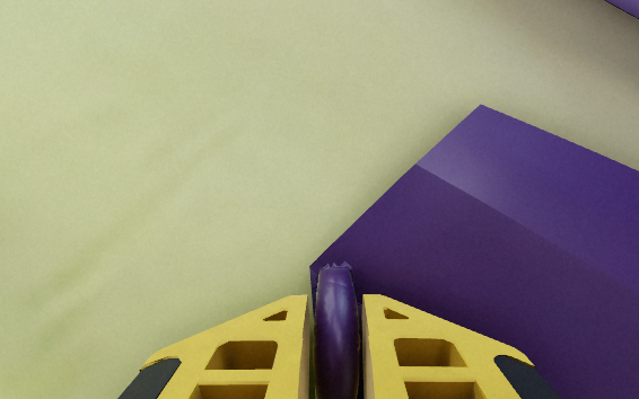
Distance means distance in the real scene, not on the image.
Euclidean distance the spot at pixel (624, 298) to the spot at pixel (595, 363) = 1.6 cm
depth at the spot at pixel (545, 333) = 9.0 cm
camera depth of the spot at pixel (595, 363) = 8.7 cm
the spot at pixel (366, 301) observed depth = 8.7 cm
the spot at pixel (624, 298) z-depth = 8.7 cm
the spot at pixel (632, 256) distance from lens = 8.9 cm
camera range to the spot at pixel (559, 302) = 9.0 cm
range to the spot at pixel (247, 357) = 7.5 cm
